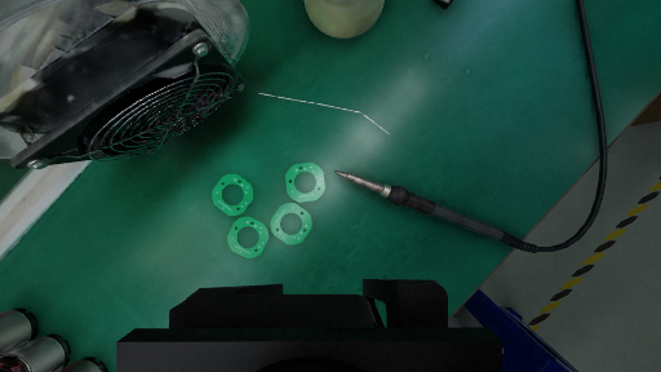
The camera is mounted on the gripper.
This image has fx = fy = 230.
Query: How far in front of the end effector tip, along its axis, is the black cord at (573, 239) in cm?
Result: Approx. 8 cm.
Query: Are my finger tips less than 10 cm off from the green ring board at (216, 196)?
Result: No.
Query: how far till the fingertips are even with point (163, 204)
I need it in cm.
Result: Approx. 9 cm.
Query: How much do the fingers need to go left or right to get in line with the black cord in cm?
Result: Right 26 cm.
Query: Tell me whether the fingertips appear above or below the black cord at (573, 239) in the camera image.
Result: Below.
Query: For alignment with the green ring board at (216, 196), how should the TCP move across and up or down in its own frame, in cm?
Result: Left 12 cm and up 6 cm.
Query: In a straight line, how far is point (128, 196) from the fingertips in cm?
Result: Approx. 24 cm.
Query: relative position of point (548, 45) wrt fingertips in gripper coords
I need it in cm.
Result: Right 23 cm, up 22 cm and forward 8 cm.
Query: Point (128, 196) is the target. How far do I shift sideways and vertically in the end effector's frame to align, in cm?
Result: Left 21 cm and up 6 cm.
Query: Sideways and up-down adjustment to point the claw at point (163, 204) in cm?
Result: Left 17 cm and up 5 cm.
